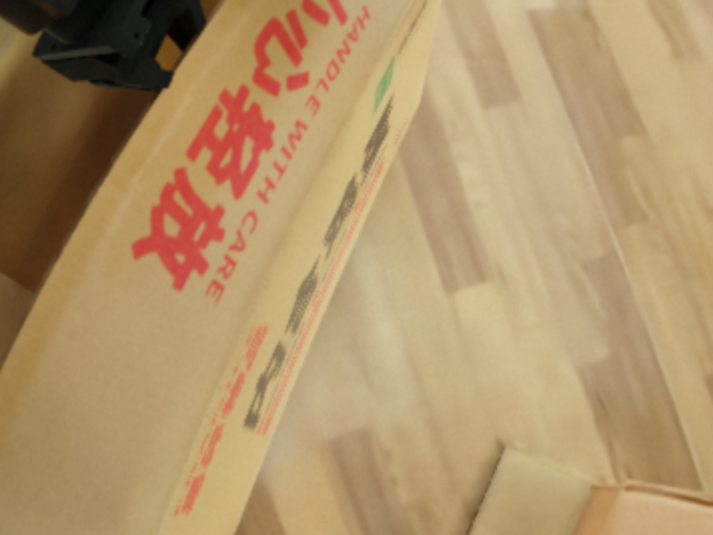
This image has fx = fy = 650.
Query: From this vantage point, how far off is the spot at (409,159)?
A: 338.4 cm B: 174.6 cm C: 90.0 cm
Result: C
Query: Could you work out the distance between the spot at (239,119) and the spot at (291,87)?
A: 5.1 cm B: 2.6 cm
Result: A
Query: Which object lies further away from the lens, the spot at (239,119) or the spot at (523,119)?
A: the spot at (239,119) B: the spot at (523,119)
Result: B
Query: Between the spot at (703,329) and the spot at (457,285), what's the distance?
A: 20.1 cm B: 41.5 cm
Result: B
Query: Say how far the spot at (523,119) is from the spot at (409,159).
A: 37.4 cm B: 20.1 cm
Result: B
